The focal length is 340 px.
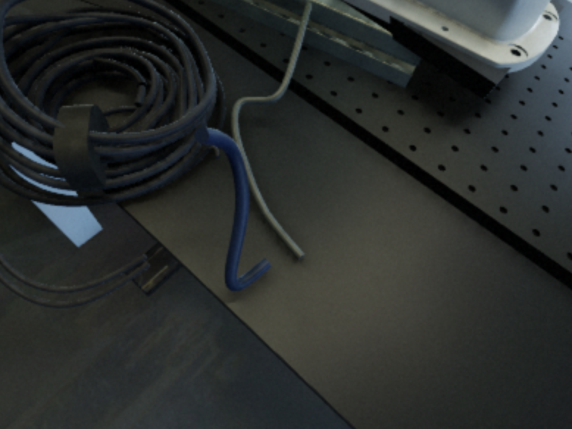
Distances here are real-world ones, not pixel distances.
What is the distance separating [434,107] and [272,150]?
0.475ft

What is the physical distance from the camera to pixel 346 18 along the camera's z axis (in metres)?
0.254

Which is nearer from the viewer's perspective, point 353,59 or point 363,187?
point 363,187

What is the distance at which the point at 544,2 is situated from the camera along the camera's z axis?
22.5 centimetres

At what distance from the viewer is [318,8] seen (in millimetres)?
258

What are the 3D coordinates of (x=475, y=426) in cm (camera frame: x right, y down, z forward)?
(10.1, 11.1, 18.4)

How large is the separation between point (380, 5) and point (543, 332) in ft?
0.820

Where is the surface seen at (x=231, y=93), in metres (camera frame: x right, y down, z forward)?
(-0.043, -0.099, 0.267)

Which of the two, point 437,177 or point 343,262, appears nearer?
point 343,262

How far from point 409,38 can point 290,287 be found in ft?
0.660

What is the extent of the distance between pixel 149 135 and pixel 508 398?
24.9 centimetres

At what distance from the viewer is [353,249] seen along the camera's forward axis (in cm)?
22.0

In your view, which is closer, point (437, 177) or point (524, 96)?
point (437, 177)

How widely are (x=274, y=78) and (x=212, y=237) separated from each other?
5.98 inches

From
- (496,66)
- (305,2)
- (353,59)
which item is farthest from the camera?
(353,59)

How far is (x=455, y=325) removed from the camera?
20.7 cm

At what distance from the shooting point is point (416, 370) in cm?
19.2

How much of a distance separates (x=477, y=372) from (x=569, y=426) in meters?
0.055

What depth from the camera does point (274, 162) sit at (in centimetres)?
24.3

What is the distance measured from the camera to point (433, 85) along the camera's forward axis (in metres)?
0.287

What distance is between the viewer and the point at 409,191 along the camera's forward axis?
24.7 cm

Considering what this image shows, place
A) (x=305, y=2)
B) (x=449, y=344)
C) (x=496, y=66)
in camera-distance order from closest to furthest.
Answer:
(x=449, y=344) → (x=496, y=66) → (x=305, y=2)

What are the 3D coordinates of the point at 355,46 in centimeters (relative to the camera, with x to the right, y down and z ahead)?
(6.0, -14.4, 27.4)
